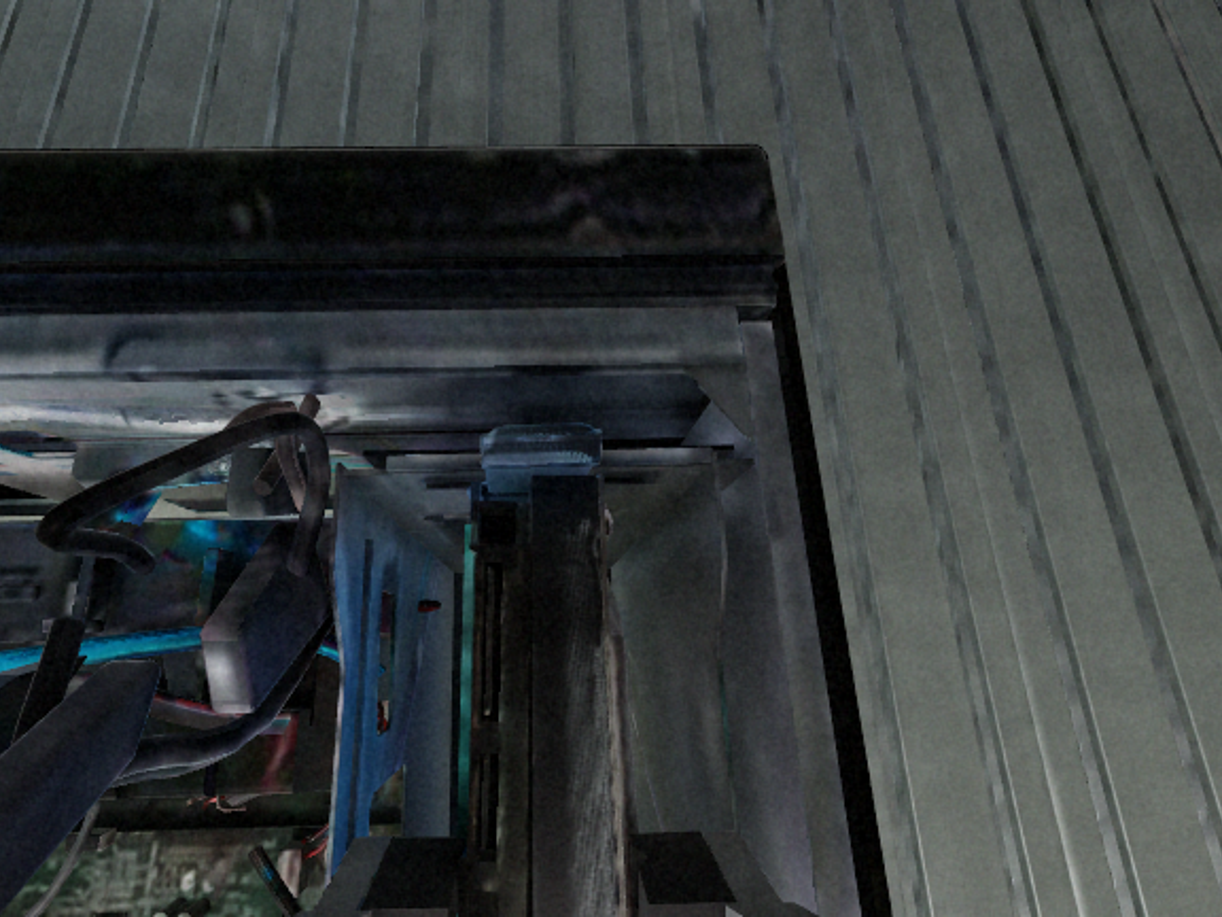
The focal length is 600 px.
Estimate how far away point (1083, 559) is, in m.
0.26
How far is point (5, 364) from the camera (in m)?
0.09
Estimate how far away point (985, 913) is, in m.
0.22
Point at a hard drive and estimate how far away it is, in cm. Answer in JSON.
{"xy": [546, 820], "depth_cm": 7.5}
